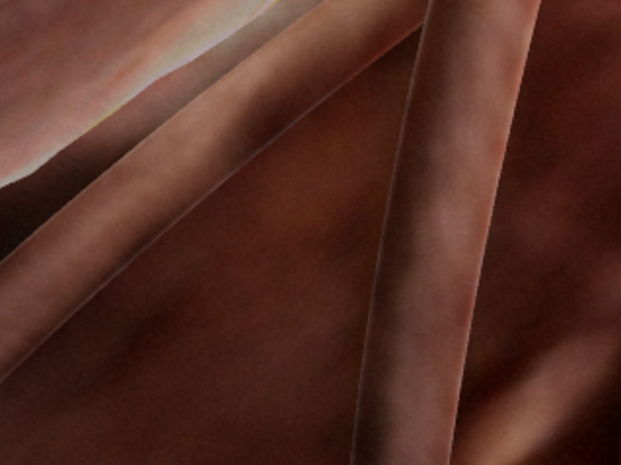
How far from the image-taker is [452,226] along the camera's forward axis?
0.227 ft

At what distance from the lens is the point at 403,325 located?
0.229 feet

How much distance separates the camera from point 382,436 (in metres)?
0.07

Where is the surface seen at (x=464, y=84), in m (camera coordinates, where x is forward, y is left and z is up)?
(0.069, -0.009, 0.009)

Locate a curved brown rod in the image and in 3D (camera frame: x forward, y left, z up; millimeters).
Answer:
[433,236], at (69, -8, 0)

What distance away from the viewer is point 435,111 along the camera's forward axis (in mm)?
69

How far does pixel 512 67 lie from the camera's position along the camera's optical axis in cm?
7.0

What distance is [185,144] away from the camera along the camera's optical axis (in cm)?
7.3

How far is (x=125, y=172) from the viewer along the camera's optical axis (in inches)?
2.86

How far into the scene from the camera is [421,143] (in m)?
0.07

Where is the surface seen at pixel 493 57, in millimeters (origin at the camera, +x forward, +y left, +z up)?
(69, -11, 10)
